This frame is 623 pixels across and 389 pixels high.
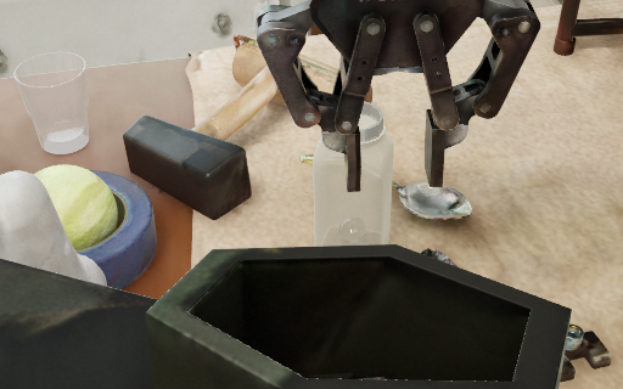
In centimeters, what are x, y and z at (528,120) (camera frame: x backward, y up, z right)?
(-82.9, 5.6, 16.6)

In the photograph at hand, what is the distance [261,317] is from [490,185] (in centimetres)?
54.5

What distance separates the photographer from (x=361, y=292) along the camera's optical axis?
0.234m

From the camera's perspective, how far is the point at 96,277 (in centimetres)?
62.5

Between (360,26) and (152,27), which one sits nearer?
(360,26)

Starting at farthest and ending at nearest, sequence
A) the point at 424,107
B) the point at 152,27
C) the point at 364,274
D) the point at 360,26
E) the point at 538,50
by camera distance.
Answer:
the point at 152,27 → the point at 538,50 → the point at 424,107 → the point at 360,26 → the point at 364,274

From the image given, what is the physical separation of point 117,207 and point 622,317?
1.090 feet

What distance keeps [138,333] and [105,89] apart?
65.1 cm

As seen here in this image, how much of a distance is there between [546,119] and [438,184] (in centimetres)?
28.2

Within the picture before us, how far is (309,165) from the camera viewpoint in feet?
2.585

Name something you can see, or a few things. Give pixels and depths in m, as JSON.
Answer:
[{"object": "clear small cup", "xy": [65, 106], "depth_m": 0.779}, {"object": "long utensil", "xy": [448, 197], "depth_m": 0.743}, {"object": "black block", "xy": [223, 170], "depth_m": 0.721}]

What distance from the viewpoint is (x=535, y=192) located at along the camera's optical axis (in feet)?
2.476

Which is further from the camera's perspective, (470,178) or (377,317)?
(470,178)

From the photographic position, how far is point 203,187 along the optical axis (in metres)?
0.721

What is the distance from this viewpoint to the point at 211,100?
0.865m

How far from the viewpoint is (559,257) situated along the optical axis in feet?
2.291

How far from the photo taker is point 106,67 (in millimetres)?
916

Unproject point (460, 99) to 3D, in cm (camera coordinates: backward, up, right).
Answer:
(-55.1, 4.8, 7.6)
